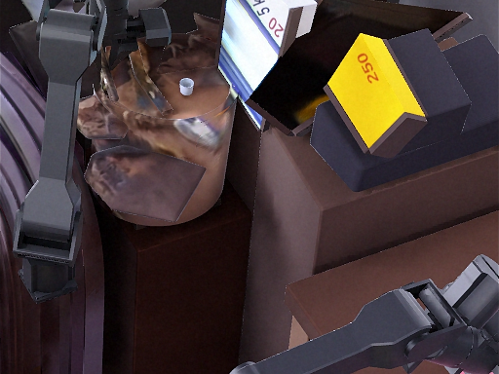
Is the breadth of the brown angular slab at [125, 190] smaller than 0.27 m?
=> Yes.
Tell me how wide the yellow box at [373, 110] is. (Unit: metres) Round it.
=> 0.1 m.
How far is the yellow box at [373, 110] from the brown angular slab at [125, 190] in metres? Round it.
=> 0.4 m.
